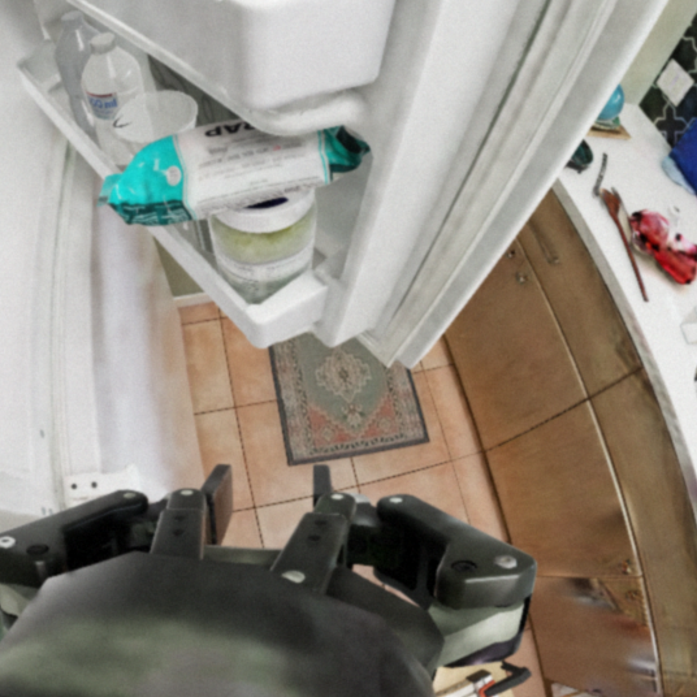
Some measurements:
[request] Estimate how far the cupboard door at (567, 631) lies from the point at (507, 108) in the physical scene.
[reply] 148.4 centimeters
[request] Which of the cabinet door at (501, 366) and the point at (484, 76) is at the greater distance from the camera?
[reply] the cabinet door at (501, 366)
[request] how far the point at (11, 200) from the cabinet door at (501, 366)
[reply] 130.7 centimeters
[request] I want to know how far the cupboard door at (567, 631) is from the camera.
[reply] 112.9 centimeters
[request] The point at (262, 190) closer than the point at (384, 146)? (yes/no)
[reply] no
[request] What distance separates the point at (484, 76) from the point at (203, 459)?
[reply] 146.2 centimeters
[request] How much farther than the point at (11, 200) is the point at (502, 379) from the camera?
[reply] 91.2 centimeters
